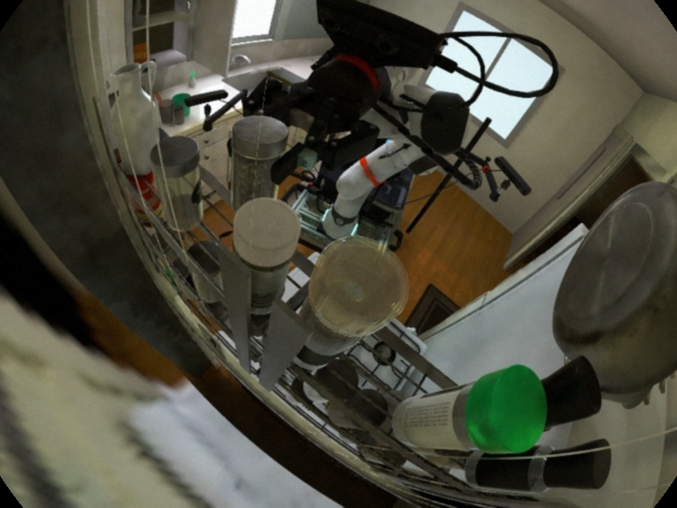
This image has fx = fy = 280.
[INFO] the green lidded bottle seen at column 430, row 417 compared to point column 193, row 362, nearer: The green lidded bottle seen at column 430, row 417
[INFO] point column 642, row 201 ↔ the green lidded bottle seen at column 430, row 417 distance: 32 centimetres
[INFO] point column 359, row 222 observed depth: 137 centimetres
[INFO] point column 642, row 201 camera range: 17 centimetres
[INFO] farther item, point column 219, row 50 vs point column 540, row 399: Point column 219, row 50
